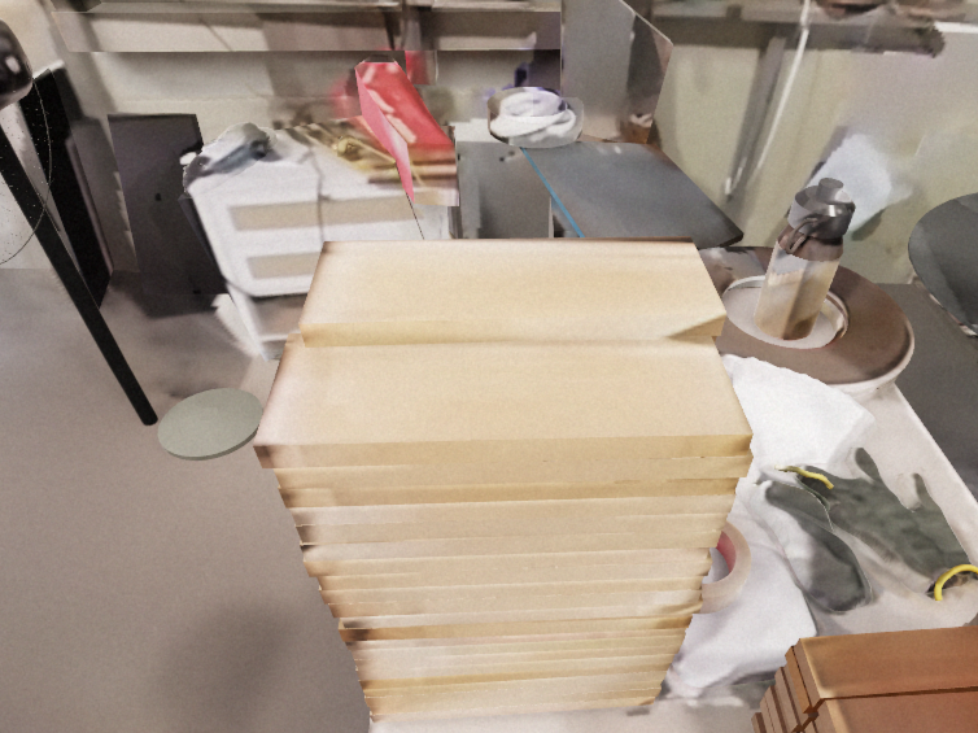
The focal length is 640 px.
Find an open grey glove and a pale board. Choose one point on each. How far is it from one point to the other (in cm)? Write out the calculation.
Open grey glove: pixel (861, 500), depth ≈ 76.0 cm
Pale board: pixel (349, 594), depth ≈ 42.1 cm
Difference in the image plane ≈ 49.6 cm
Depth difference = 76.0 - 42.1 = 33.9 cm
Distance = √(difference in the image plane² + depth difference²) = √(49.6² + 33.9²) = 60.1 cm
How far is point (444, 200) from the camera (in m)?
1.740
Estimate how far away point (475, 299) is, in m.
0.385
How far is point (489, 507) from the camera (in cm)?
36.9
